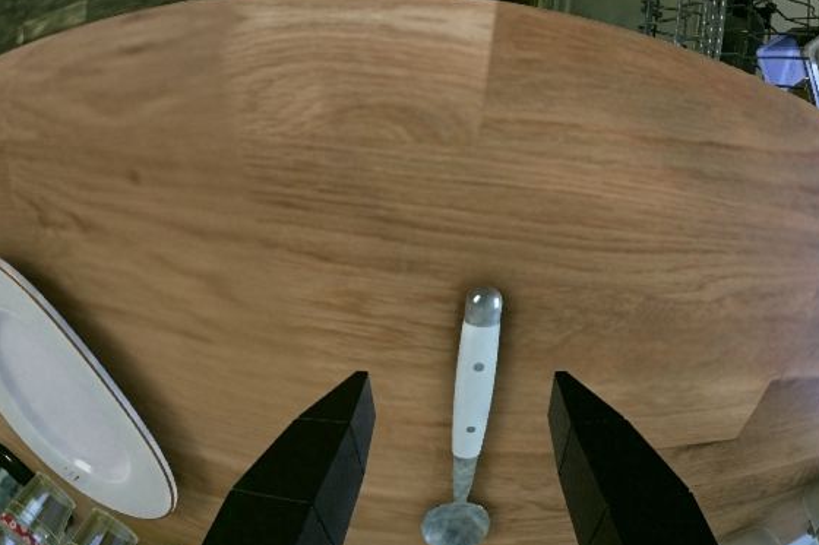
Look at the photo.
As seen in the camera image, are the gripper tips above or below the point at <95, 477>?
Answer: The gripper tips appear above the point at <95, 477> in the camera image.
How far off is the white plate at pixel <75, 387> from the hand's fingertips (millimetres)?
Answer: The gap is 277 millimetres.
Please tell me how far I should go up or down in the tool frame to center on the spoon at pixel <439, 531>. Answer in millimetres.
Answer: You'd move 168 millimetres down.
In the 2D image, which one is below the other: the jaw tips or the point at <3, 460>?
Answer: In the 2D image, the point at <3, 460> is below the jaw tips.
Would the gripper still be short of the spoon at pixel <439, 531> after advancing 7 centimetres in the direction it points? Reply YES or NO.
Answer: NO
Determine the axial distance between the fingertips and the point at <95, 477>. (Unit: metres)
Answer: About 0.036 metres, forward only.
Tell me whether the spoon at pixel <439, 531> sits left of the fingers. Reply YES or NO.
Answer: YES
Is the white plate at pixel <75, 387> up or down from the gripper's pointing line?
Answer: It's down.
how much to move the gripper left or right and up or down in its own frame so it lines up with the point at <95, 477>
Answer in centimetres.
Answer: You'd move 30.8 centimetres left and 17.3 centimetres down.
